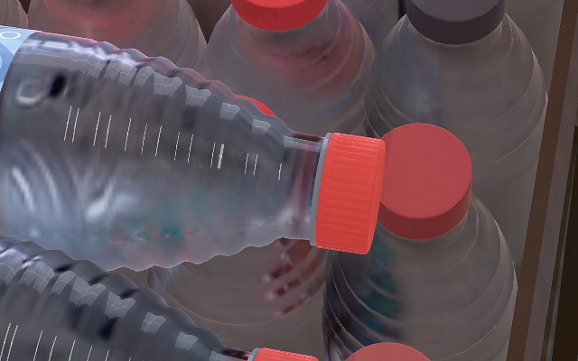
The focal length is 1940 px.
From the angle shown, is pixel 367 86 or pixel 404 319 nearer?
pixel 404 319

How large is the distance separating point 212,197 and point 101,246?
0.032 m

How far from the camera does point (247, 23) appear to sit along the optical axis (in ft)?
1.937

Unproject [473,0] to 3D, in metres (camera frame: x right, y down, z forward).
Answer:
(0.054, -0.053, 0.565)

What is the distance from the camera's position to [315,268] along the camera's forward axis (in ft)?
1.912

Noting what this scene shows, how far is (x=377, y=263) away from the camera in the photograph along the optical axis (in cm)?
55.5

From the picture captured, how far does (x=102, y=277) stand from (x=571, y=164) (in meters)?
0.380

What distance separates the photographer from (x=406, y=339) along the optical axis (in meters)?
0.564

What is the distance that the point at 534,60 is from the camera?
61.3cm

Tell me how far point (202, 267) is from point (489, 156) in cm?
9.9

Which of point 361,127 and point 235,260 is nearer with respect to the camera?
point 235,260

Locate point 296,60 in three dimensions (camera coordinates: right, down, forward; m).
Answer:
(0.002, -0.037, 0.597)

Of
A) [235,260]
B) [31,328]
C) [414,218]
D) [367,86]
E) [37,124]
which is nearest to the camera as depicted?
[31,328]

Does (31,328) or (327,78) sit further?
(327,78)

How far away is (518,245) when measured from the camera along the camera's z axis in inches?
25.94

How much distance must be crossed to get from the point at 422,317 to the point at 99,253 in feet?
0.351

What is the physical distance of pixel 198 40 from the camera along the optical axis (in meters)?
0.639

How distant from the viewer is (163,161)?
19.24 inches

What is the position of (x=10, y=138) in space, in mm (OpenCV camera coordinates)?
(-70, -11, 488)

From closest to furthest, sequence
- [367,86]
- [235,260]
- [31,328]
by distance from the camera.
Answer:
[31,328], [235,260], [367,86]

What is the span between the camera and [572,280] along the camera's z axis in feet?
3.018

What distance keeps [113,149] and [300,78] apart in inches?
4.93

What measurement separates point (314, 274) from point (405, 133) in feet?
0.213
